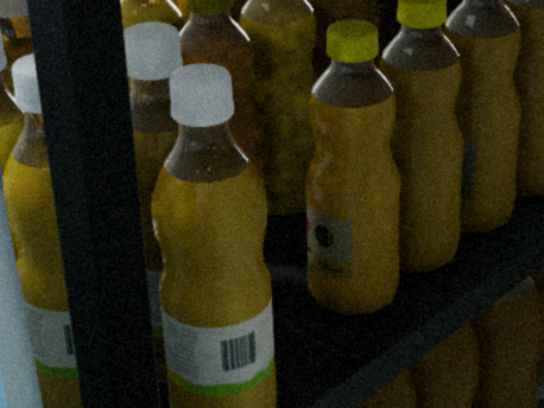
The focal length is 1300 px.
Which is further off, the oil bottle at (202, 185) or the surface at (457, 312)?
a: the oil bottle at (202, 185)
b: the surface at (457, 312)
b
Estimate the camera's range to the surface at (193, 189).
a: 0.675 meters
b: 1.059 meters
a
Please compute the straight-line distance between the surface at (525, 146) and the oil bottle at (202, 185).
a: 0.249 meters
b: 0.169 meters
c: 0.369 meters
c
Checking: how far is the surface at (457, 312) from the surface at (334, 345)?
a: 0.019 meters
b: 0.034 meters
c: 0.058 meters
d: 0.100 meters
d
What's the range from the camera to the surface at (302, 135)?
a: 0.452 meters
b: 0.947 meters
b
